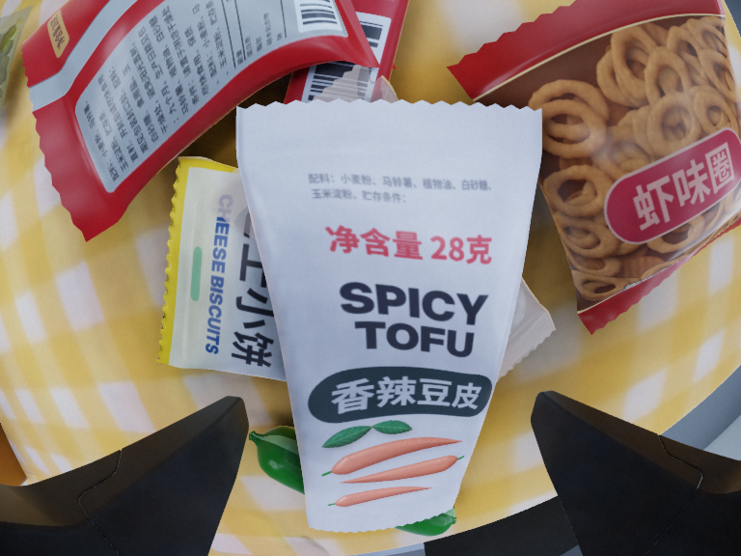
What's the along-axis gap between the gripper tips and the spot at (553, 549) in cm?
4.0 centimetres.
how much to move the arm left or right and up or down so it lines up with the red snack packet located at (388, 31)
I need it in cm.
Left: 0.1 centimetres; up: 9.9 centimetres.
how far forward must the claw go to be level with the red snack packet located at (388, 31)
I need it in cm.
1.5 centimetres.
Quick one: depth of the spot at (228, 365) in cm?
8.3 centimetres.
Given the gripper's current pointing direction, how far ahead of the fingertips is the spot at (420, 510) in cm?
0.8 centimetres.
To line the hand up with the spot at (553, 549), how far left or right, and how far up or down in cm?
Right: 13.4 centimetres; down: 18.6 centimetres.
does the gripper's pointing line pass within 2 centimetres of the spot at (228, 365)
Reply YES or NO.
NO.
Operator question: is the spot at (420, 510) on the right of the gripper? Reply YES or NO.
YES.
